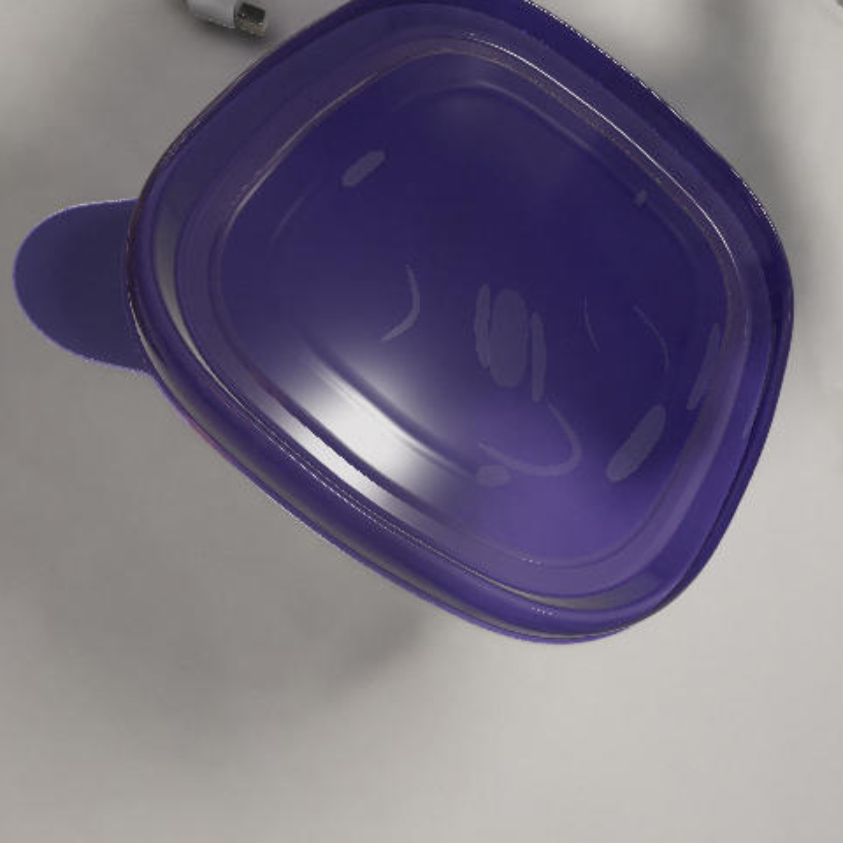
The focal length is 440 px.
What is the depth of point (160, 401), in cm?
9.6
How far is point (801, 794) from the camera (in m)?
0.114
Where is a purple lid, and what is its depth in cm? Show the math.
Location: (436, 329)
Opposite edges: (205, 108), (742, 497)
Size in pixels = √((742 - 205)² + (497 - 108)²) = 663 px
Actual size ≈ 16.4 cm
Distance = focal length · actual size / size in pixels = 440 · 16.4 / 663 = 10.9 cm
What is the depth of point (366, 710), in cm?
9.2
